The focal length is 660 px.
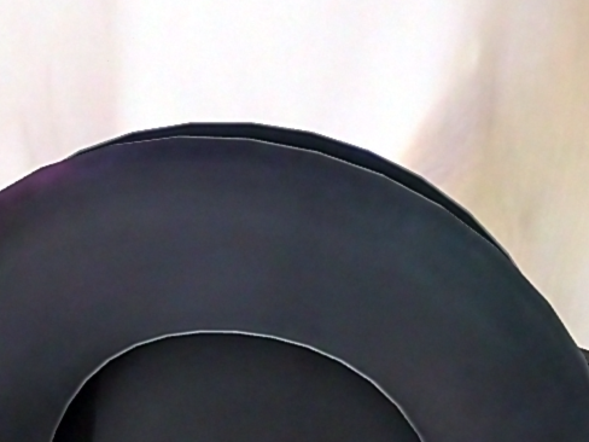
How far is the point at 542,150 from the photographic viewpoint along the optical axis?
322mm

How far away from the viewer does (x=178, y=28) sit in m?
0.320

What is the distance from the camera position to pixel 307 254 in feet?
0.229

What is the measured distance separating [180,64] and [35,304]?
0.889 ft

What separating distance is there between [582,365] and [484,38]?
260 millimetres

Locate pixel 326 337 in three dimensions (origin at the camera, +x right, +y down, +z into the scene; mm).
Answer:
(3, 13, 74)

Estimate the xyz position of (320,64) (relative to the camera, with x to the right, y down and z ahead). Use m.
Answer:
(0.010, -0.071, 0.320)

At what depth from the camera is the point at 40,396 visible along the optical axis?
0.074 m

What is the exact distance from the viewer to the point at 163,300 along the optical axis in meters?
0.072

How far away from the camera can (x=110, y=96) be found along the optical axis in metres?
0.319

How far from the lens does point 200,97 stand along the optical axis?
0.333 m

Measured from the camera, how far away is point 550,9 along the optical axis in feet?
0.957

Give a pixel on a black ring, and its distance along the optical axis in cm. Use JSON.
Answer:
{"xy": [198, 327], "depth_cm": 7.4}

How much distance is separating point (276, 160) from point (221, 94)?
27.2 centimetres

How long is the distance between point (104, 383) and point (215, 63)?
0.257m
